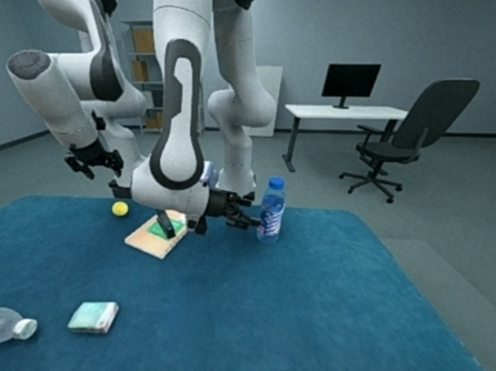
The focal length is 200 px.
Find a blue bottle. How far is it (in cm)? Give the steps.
Pixel: (268, 213)
Edges: (260, 214), (281, 217)
Size in the image = sqrt((281 - 260)^2 + (217 - 214)^2) = 21 px
Physical size: about 6.0 cm
Distance = focal length * physical size / size in the image = 200 * 6.0 / 21 = 57.1 cm
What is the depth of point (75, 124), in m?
0.44
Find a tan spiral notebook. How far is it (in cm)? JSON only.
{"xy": [145, 239], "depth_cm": 62.6}
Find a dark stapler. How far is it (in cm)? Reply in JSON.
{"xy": [169, 234], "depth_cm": 61.8}
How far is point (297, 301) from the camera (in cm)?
47.0
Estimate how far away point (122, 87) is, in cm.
48.7
